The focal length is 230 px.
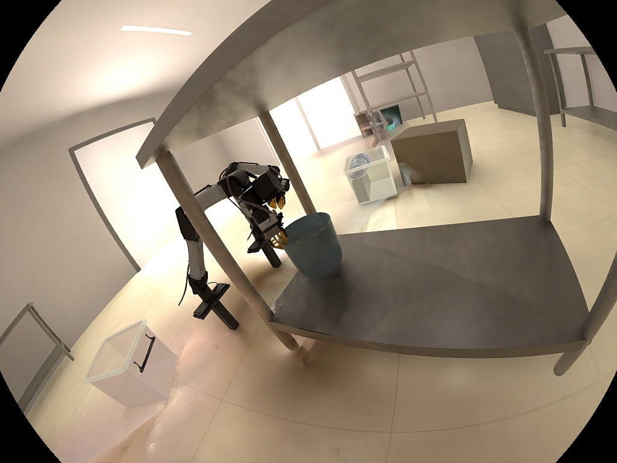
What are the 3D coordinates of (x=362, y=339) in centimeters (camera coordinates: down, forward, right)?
(25.4, 50.0, 12.7)

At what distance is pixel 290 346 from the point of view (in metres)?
0.759

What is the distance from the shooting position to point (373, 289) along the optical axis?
625 millimetres

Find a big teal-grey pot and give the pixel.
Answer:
[327,245]

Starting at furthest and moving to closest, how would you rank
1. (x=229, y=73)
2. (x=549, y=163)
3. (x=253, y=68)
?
1. (x=549, y=163)
2. (x=253, y=68)
3. (x=229, y=73)

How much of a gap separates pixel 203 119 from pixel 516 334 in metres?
0.765

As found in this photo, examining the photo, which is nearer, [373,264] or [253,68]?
[253,68]

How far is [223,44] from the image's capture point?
7.85 inches

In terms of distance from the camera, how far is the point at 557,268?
1.101 ft

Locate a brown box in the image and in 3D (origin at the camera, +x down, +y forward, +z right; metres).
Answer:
[426, 157], at (-0.474, 1.315, 0.760)

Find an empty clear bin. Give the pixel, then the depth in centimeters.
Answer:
(138, 350), 72.9 centimeters

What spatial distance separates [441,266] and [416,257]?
3.66 inches

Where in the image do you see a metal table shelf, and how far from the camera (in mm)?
[434,286], 531 mm

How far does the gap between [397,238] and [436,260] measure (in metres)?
0.192

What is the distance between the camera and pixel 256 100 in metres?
0.493

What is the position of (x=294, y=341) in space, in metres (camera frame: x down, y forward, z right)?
(0.390, 0.764, -0.050)

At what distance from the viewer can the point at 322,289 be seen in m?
0.723

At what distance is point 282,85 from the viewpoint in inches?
17.67

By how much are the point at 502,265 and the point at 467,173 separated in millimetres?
1059

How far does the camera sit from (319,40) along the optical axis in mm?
237

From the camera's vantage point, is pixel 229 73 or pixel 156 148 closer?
pixel 229 73
